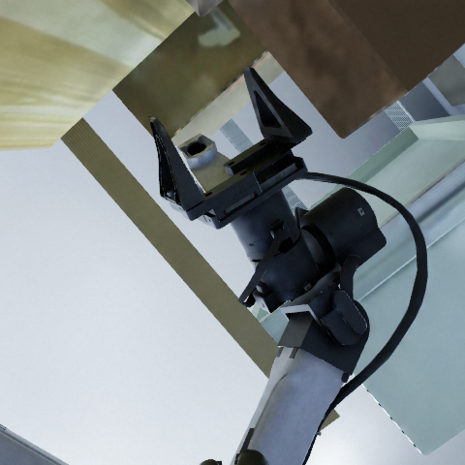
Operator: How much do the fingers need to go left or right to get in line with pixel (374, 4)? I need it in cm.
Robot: 9.8 centimetres right
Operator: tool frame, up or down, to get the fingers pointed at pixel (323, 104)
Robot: Down
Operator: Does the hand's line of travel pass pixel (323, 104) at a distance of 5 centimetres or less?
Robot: No
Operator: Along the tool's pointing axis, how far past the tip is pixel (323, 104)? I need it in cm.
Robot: 40.5 centimetres
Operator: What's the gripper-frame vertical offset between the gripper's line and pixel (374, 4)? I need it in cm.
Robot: 0.5 centimetres up
